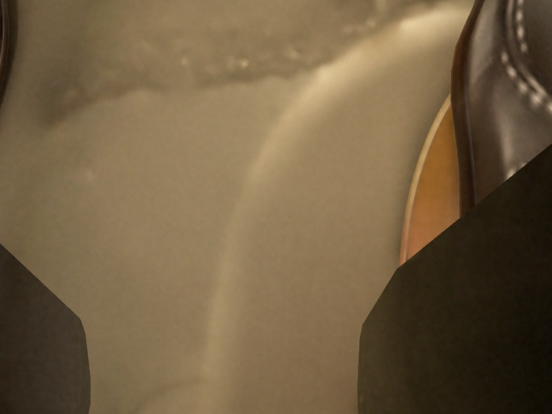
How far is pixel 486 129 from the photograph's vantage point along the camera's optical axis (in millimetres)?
252

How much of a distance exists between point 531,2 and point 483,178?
61mm

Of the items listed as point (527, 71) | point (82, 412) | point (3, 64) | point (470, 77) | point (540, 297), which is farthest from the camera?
point (3, 64)

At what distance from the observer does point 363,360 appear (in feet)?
0.252

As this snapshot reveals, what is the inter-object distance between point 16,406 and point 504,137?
0.211 metres

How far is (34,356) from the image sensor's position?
0.060 m

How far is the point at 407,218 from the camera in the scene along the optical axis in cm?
31.3

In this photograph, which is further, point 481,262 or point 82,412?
point 82,412

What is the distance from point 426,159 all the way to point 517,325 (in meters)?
0.275

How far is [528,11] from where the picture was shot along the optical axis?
25.0 cm

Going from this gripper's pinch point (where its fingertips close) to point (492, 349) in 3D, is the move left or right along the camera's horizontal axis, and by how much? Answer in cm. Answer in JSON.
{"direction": "right", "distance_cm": 1.7}

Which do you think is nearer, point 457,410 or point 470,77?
point 457,410

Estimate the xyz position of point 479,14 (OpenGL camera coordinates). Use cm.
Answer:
(7.4, 7.0, -27.3)

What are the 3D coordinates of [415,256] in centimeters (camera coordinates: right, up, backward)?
(0.9, -0.3, -5.1)

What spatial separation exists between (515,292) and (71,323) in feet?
0.166

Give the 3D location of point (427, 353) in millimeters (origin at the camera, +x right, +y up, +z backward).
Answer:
(10, -10, -49)

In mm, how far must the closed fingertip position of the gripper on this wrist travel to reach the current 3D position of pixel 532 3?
212

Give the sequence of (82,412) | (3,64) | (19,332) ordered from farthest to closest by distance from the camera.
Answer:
(3,64) → (82,412) → (19,332)

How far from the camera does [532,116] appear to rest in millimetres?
236

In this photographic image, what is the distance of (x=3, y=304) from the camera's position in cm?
5.3

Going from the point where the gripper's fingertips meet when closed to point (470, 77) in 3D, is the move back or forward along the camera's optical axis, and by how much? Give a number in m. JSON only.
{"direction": "forward", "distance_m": 0.187}

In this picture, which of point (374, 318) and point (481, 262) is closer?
point (481, 262)

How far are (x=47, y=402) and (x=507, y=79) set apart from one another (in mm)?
212

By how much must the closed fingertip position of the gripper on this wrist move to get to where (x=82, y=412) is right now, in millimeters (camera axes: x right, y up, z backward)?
(-14, -12, -1)

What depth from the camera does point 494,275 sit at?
3.6cm

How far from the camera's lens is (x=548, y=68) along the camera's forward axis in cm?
23.9

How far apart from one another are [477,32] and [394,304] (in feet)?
0.744
